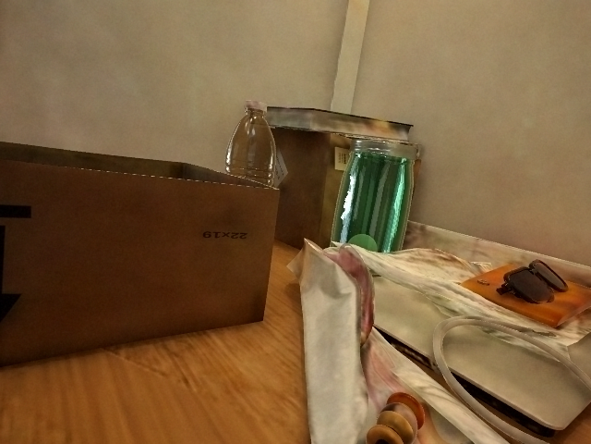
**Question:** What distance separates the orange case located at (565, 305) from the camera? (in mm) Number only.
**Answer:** 336

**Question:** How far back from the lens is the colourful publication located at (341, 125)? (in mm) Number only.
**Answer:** 511

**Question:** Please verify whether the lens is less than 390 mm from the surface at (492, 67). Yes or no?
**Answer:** No.

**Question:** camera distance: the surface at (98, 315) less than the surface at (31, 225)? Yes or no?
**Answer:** No.

